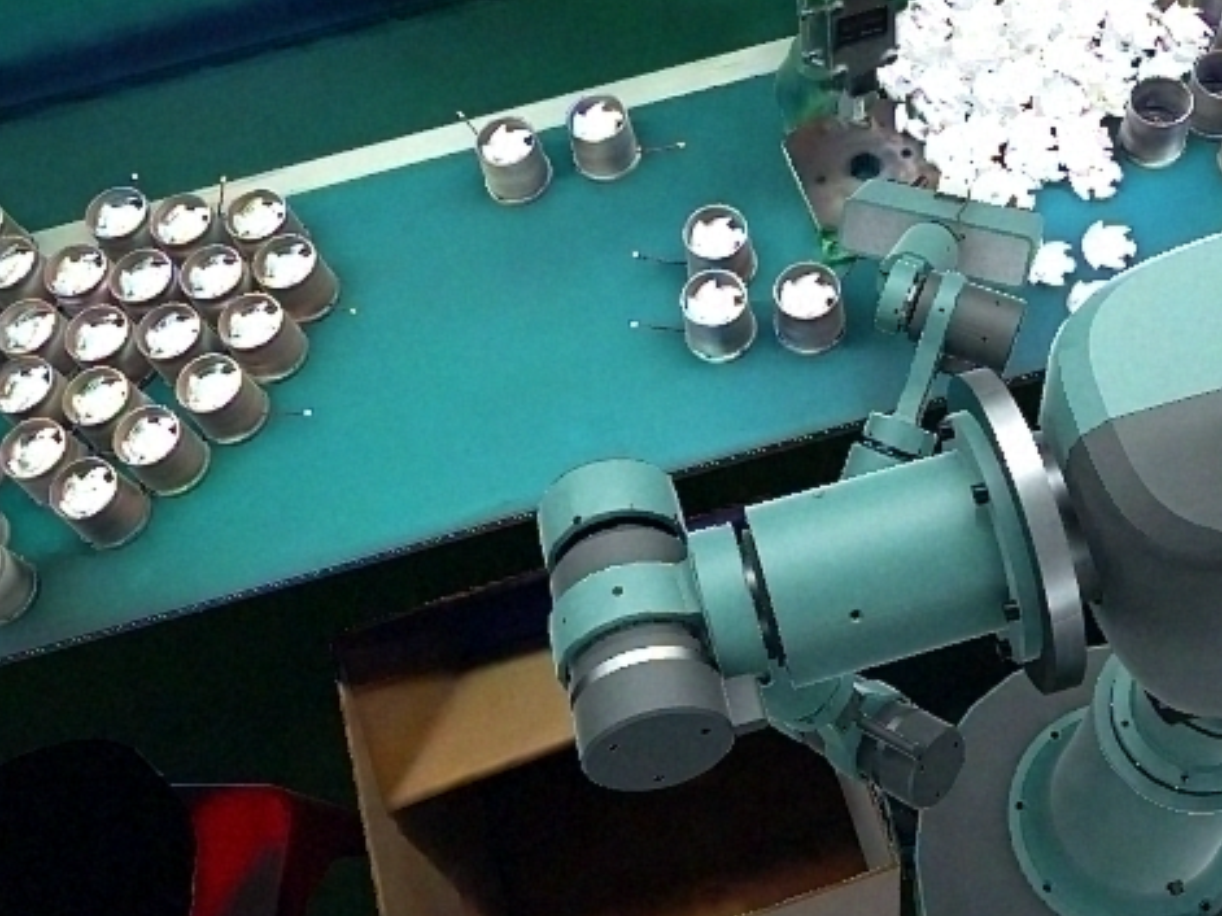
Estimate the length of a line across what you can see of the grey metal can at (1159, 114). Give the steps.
Physical span ~ 8.4 cm
Edge pixels: (1143, 168), (1170, 78)
Span in the image = sqrt((1170 - 1143)**2 + (168 - 78)**2) = 94 px
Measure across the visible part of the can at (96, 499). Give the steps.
Physical span ~ 8.4 cm
Edge pixels: (64, 467), (137, 539)
Span in the image = sqrt((137 - 64)**2 + (539 - 467)**2) = 103 px
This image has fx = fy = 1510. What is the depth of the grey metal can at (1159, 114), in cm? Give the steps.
Distance from the camera = focal length * physical span / span in the image = 1510 * 8.4 / 94 = 134.9 cm
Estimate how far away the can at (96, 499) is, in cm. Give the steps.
Distance from the camera = focal length * physical span / span in the image = 1510 * 8.4 / 103 = 123.1 cm
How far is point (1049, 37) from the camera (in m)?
1.452
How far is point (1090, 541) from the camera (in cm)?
71.1
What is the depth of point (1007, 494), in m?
0.704
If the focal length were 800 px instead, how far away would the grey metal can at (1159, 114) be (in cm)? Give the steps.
Distance from the camera = focal length * physical span / span in the image = 800 * 8.4 / 94 = 71.5 cm
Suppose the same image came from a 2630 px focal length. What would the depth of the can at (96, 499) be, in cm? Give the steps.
Distance from the camera = focal length * physical span / span in the image = 2630 * 8.4 / 103 = 214.5 cm
